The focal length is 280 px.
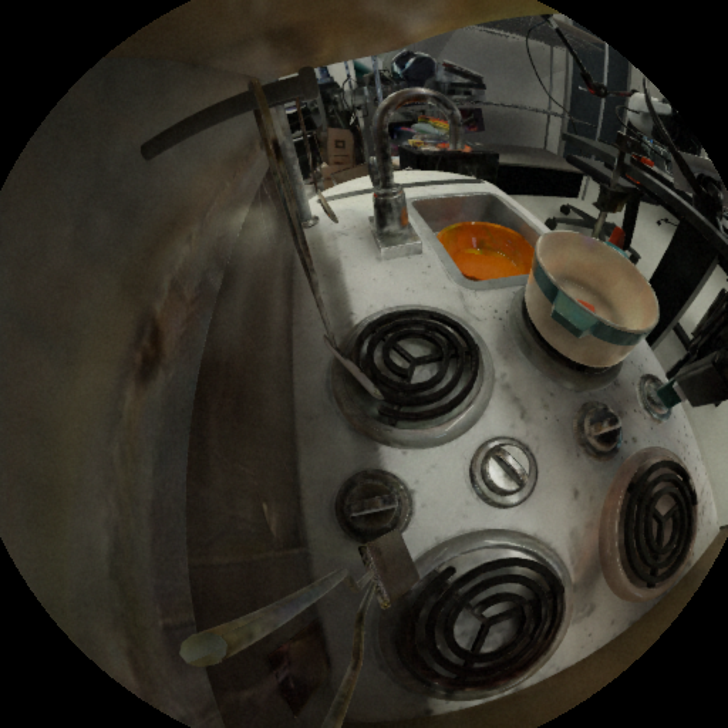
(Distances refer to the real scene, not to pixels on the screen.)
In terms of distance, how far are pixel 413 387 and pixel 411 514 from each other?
0.292 feet

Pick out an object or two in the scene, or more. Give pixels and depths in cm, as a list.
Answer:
- hanging utensil (286, 191): 5.6 cm
- hob knob (499, 462): 16.0 cm
- faucet (445, 104): 18.3 cm
- sink (474, 204): 40.7 cm
- cream pot (582, 330): 13.5 cm

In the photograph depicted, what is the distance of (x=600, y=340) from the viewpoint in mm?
146

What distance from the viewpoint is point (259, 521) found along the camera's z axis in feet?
0.384

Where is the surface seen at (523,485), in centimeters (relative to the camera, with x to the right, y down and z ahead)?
(10.7, 8.1, 15.2)

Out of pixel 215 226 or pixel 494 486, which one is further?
pixel 494 486

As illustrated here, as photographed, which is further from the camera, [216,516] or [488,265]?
[488,265]

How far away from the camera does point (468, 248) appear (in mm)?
406

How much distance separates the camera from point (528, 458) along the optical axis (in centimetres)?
16.0

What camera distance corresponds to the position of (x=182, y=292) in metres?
0.064

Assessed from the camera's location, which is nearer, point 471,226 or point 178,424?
point 178,424

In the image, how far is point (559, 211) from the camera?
1.385 meters

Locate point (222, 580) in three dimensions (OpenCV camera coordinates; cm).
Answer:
(-5.3, 8.1, 7.2)

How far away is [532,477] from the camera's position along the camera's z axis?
158 mm

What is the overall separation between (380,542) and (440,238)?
39.1 centimetres

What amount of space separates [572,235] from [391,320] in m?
0.198

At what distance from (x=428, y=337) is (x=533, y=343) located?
0.095 meters

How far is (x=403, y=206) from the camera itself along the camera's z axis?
0.935ft
